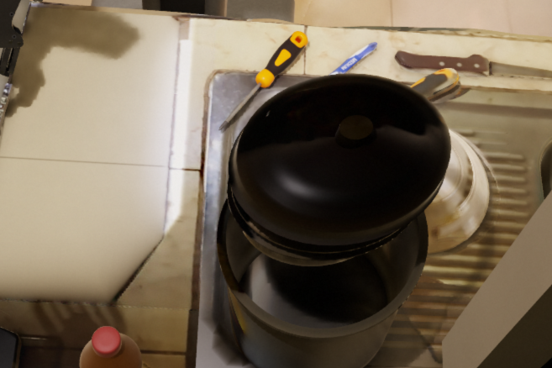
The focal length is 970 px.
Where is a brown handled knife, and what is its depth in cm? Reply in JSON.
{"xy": [409, 60], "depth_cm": 142.2}
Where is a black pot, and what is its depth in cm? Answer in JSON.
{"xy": [323, 149], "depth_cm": 93.9}
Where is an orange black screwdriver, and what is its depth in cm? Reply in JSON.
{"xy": [301, 41], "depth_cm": 140.6}
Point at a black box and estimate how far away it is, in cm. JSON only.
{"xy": [1, 362], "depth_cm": 114.8}
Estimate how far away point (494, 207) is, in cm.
134.3
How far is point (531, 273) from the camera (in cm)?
54.7
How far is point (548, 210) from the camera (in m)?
0.528
